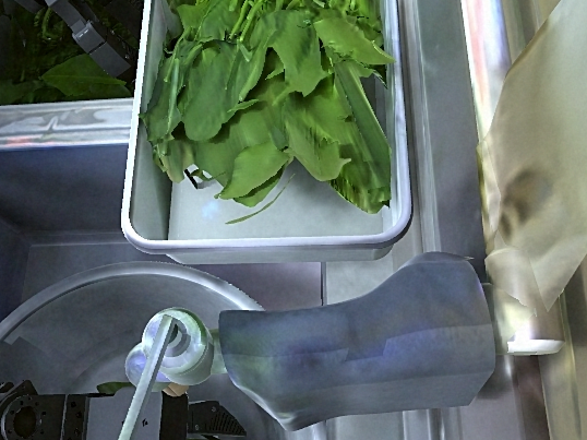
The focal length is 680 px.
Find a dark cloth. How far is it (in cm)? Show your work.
Location: (412, 361)
Endpoints: (239, 388), (489, 316)
Size in the image = √((489 - 239)² + (388 - 316)²) = 260 px
Actual size ≈ 11.5 cm
Distance from the camera = focal length × actual size / size in the image = 680 × 11.5 / 260 = 30.1 cm
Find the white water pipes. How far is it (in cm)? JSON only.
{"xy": [487, 60], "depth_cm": 32.1}
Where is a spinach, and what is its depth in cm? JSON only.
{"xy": [271, 75], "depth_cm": 50.3}
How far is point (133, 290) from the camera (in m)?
0.71
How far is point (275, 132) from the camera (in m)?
0.51
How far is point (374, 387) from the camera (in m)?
0.30
